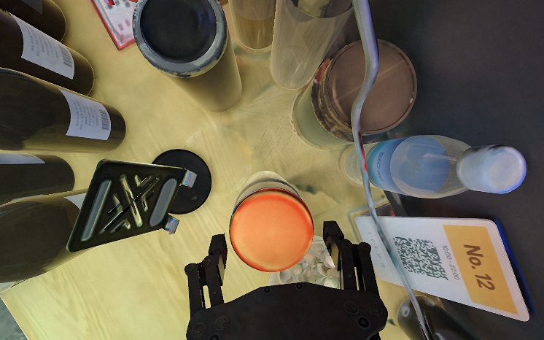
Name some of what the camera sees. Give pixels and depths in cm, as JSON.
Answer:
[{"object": "clear flask", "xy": [300, 48], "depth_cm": 22.4}, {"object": "water bottle", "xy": [398, 159], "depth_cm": 22.2}, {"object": "black phone stand", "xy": [170, 180], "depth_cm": 23.3}]

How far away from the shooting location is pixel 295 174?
0.364 m

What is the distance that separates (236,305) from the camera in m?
0.112

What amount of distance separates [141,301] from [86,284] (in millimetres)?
88

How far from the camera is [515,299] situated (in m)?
0.233

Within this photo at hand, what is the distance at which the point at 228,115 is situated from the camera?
1.164ft

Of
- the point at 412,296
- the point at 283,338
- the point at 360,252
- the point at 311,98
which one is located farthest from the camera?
the point at 412,296

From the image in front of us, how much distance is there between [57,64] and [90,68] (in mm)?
59

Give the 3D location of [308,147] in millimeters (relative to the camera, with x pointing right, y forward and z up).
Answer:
(57, 363, 36)

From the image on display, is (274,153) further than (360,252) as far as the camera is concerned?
Yes

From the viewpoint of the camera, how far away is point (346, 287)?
0.120 m

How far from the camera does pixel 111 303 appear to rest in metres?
0.359

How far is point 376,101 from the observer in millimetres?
221

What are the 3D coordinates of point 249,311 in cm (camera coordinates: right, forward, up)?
(-1.0, 10.9, -6.6)

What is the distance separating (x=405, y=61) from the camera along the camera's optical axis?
0.724ft

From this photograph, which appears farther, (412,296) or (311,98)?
(412,296)

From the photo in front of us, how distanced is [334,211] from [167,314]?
30.6 centimetres

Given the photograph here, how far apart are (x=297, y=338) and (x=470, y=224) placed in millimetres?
239
